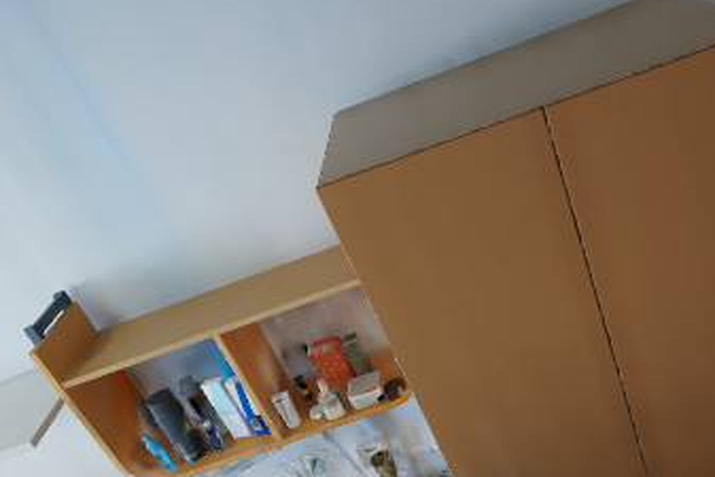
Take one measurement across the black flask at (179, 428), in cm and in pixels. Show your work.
Real span ≈ 22.0 cm
Edges: (155, 392), (201, 459)
Span in the image = √((201 - 155)² + (459 - 392)²) = 81 px
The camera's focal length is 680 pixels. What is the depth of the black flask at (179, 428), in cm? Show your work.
Depth = focal length × real span / span in the image = 680 × 22.0 / 81 = 184.7 cm
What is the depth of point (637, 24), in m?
1.406
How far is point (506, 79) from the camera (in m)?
1.387
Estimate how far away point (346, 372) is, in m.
1.875
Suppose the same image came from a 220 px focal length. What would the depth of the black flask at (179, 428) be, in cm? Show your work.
Depth = focal length × real span / span in the image = 220 × 22.0 / 81 = 59.8 cm
